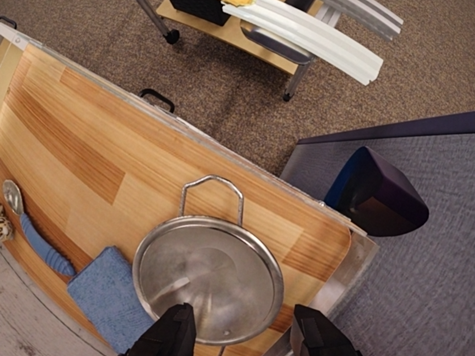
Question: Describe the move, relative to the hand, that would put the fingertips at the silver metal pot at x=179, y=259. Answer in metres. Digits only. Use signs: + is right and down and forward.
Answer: -0.05, -0.02, +0.05

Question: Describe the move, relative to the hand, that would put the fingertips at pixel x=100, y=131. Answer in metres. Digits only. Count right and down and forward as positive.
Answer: -0.11, -0.11, +0.05

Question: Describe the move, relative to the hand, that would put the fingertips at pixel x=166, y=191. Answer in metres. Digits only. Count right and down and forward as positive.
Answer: -0.05, -0.07, +0.05

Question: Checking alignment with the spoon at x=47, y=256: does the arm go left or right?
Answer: left

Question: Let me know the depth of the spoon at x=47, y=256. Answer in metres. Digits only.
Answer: 0.14

